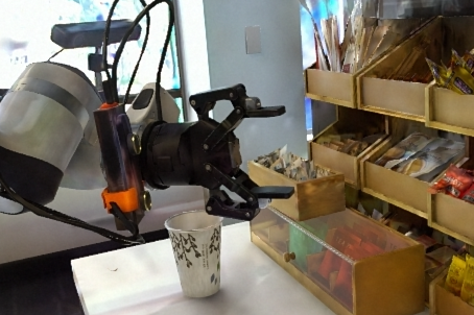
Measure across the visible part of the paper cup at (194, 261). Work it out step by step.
Actual span ≈ 13.2 cm
Endpoints: (194, 210), (194, 297)
Span in pixels = 297 − 210 = 87 px
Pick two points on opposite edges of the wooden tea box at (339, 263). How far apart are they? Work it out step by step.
Actual span ≈ 14.3 cm
Endpoints: (313, 294), (376, 220)
Span in pixels = √((376 − 313)² + (294 − 220)²) = 97 px
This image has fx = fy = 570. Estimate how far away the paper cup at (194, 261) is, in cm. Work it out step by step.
Distance from the camera = focal length × actual span / span in pixels = 570 × 13.2 / 87 = 86.5 cm
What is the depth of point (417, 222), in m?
0.931
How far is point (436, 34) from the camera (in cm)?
88.0
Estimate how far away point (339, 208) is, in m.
0.896
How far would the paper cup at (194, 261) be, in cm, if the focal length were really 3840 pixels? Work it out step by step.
Distance from the camera = focal length × actual span / span in pixels = 3840 × 13.2 / 87 = 582.6 cm
